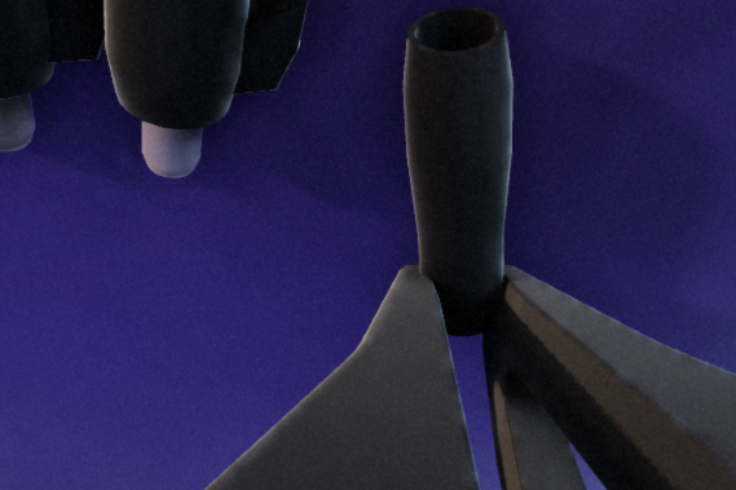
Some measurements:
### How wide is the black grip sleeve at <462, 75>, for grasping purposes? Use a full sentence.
Width-wise, the black grip sleeve at <462, 75> comes in at 1.0cm.

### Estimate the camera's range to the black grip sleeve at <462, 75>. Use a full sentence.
From the lens, the black grip sleeve at <462, 75> is about 5.1cm away.

